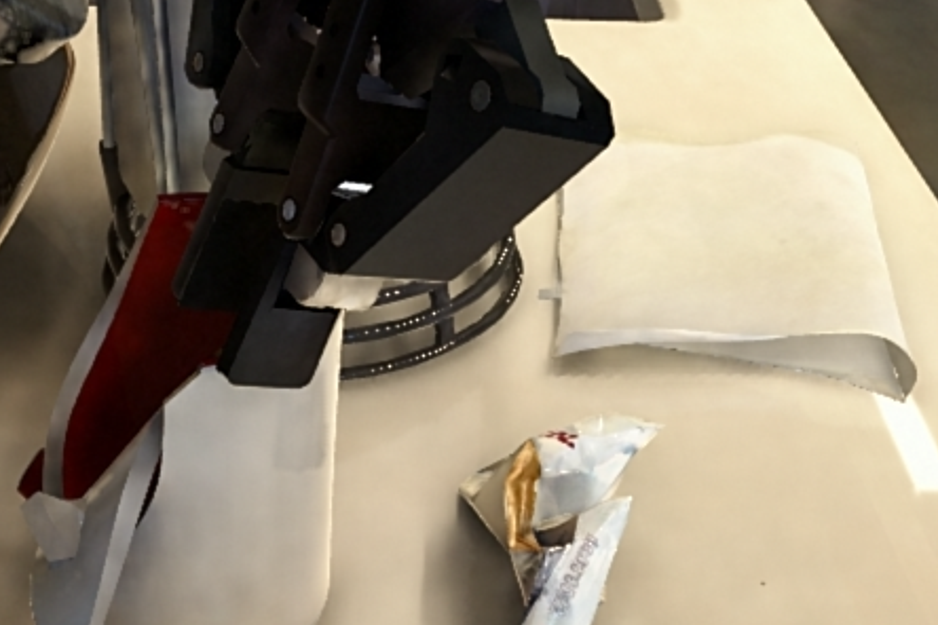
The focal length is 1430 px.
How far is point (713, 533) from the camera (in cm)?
45.2
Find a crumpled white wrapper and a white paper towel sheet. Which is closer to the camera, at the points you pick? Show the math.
Crumpled white wrapper: at (556, 474), depth ≈ 41.7 cm
White paper towel sheet: at (751, 231), depth ≈ 61.5 cm
Comparison: 41.7 < 61.5
Answer: crumpled white wrapper
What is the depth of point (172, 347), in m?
0.420
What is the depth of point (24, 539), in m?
0.435
